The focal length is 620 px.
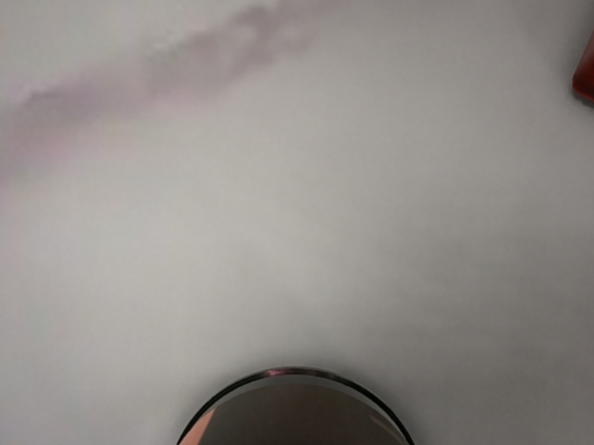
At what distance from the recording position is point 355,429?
0.506 ft

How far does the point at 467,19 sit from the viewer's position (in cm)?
20.1

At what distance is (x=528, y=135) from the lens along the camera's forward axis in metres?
0.202

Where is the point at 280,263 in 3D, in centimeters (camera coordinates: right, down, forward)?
(-0.5, 1.4, 20.4)

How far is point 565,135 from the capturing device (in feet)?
0.661

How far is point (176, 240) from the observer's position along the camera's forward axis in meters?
0.204

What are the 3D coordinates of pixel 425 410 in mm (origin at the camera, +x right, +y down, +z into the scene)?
(42, 62, 203)

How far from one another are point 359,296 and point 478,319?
0.040 meters

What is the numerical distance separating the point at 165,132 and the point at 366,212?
72 mm

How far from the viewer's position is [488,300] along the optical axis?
20.3 centimetres

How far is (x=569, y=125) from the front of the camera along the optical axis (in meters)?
0.201

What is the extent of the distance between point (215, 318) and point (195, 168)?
0.050 meters

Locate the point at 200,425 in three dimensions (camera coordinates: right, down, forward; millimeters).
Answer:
(-28, 58, 176)

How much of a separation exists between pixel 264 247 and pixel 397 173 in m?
0.050

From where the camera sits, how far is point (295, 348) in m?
0.204

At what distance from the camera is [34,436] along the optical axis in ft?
0.675

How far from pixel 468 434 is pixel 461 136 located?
0.321 ft

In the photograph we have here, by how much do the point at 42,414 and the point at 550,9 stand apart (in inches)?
8.43
